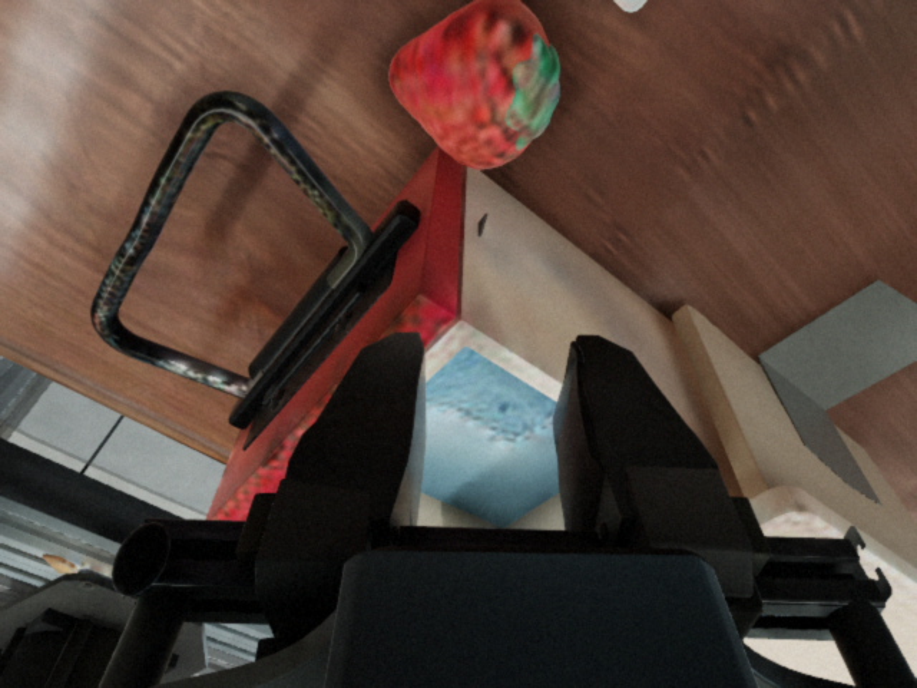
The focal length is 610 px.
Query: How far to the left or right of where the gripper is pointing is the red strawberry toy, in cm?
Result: Left by 0.3 cm.
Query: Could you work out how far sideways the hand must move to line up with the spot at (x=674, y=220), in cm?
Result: Right by 7.1 cm.
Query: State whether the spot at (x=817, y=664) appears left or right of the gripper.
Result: Right.
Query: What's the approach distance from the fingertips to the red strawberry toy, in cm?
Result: 6.8 cm.
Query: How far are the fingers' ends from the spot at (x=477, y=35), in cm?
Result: 8.8 cm.
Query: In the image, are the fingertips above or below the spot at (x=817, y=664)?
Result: Above.
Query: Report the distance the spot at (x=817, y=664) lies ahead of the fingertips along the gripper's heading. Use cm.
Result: 0.6 cm.
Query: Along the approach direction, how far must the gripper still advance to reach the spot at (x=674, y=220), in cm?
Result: 10.9 cm.
